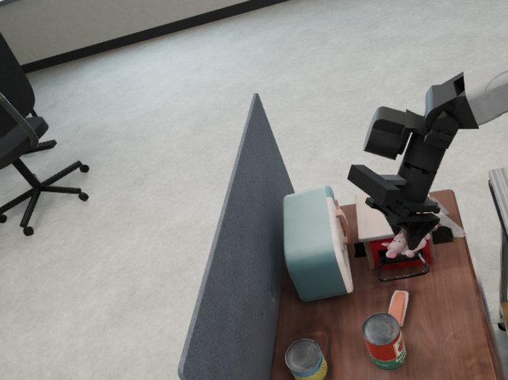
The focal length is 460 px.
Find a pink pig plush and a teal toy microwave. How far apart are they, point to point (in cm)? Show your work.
Pink pig plush: pixel (399, 245), depth ≈ 79.3 cm
Teal toy microwave: pixel (307, 219), depth ≈ 90.4 cm
Gap across the image ≈ 16.3 cm
Depth gap = 90.4 - 79.3 = 11.1 cm
Straight-line distance = √(gap across the image² + depth gap²) = √(16.3² + 11.1²) = 19.7 cm
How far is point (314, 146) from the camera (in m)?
2.56
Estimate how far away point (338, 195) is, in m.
2.20
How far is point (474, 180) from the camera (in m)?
2.01
